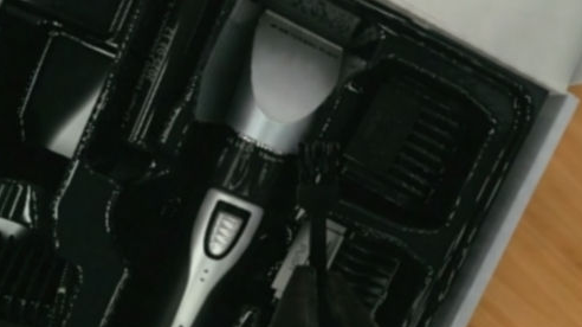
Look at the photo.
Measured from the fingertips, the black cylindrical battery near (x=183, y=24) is 9.8 cm away.
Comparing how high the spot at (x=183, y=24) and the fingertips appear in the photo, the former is higher.
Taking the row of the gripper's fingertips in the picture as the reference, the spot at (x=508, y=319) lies below it.
